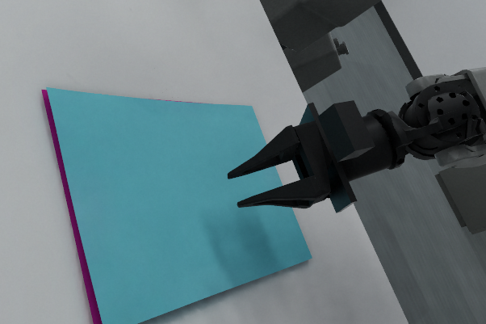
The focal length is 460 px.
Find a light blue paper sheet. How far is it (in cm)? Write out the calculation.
Location: (158, 174)
Edges: (134, 97), (208, 296)
Span in pixels = sqrt((208 - 134)**2 + (296 - 97)**2) = 212 px
Actual span ~ 21.3 cm
Depth = focal length * actual span / span in pixels = 460 * 21.3 / 212 = 46.2 cm
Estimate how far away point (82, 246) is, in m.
0.378
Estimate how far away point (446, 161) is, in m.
0.453
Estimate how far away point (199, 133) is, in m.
0.542
